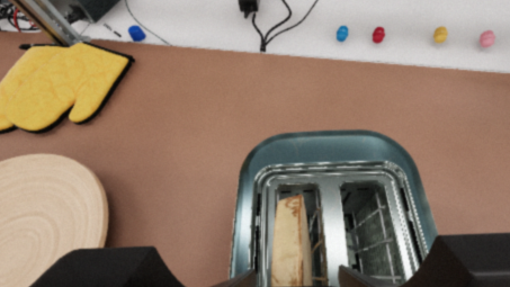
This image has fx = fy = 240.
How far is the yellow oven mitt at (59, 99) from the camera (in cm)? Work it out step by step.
True span ~ 22.0 cm
Edges: (27, 132), (109, 49)
Span in the image = sqrt((109 - 27)**2 + (132 - 49)**2) = 117 px
Distance = focal length * true span / span in the image = 240 * 22.0 / 117 = 45.1 cm
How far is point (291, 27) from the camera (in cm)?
56.9
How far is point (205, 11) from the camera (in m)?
0.625
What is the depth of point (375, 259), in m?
0.244
